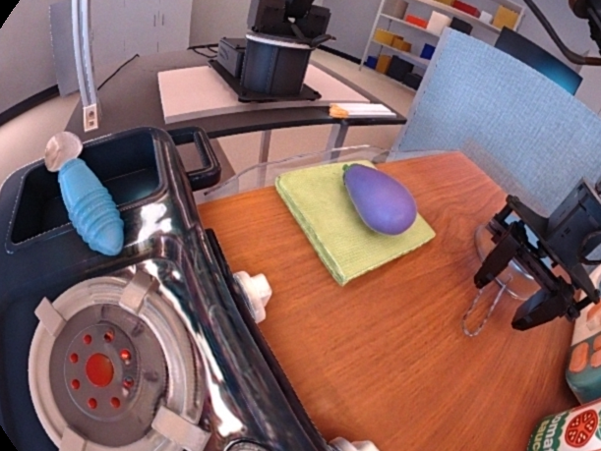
Between the tomato sauce can at <537, 430> and the blue spoon at <101, 229>, the distance is 29.3 cm.
The estimated depth of the blue spoon at <101, 229> from the camera is 9.1 cm.
Between pixel <579, 81> and pixel <445, 70>, the more distant from the lens is pixel <579, 81>.
Comparing how far pixel <318, 217> and pixel <37, 266> are from the camera, the nearer is pixel <37, 266>.
From where the picture was taken, the purple toy eggplant at <380, 206> is about 16.1 cm away.
The range from the camera to the tomato sauce can at <537, 430> is 8.7 cm.
Of pixel <517, 129> and pixel <71, 243>, the one with the larger depth is pixel <517, 129>.
The camera sees pixel <553, 258> at a depth of 10.5 cm.
